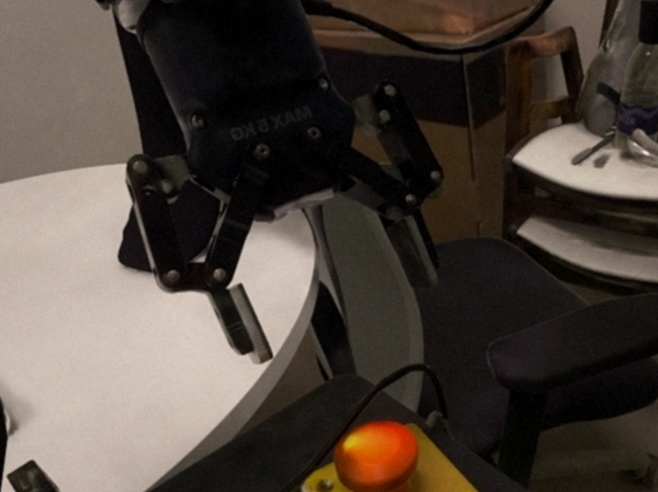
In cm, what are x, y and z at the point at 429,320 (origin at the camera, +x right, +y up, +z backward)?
(16.6, -12.3, -105.9)

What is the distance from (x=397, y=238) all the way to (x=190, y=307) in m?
0.42

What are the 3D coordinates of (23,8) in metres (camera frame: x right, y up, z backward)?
(-0.603, 0.470, -1.422)

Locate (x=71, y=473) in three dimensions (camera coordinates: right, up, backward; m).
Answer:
(-0.201, -0.180, -0.524)

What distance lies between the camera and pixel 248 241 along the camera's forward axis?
0.82m

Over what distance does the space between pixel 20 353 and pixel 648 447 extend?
119.5 cm

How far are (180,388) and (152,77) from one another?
1.131 ft

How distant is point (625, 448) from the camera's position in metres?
1.30

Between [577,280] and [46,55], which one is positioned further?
[46,55]

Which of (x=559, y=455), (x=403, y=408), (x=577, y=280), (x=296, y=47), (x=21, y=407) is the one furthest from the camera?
(x=577, y=280)

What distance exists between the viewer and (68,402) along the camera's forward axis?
1.990 feet

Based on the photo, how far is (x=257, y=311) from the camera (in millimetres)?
677

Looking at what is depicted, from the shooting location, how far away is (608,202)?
1.12 m

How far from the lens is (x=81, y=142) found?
1553 millimetres

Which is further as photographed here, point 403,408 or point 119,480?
point 119,480

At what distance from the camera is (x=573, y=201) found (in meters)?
1.17

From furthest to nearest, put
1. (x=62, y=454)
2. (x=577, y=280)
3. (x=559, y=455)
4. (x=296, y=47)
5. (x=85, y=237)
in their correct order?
(x=577, y=280)
(x=559, y=455)
(x=85, y=237)
(x=62, y=454)
(x=296, y=47)

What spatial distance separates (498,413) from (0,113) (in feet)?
3.88

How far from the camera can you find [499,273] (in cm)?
114.5

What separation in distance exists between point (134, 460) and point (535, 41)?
1.08 m

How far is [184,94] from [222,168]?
0.03 meters

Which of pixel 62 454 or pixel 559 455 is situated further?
pixel 559 455

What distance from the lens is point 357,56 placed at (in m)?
1.68
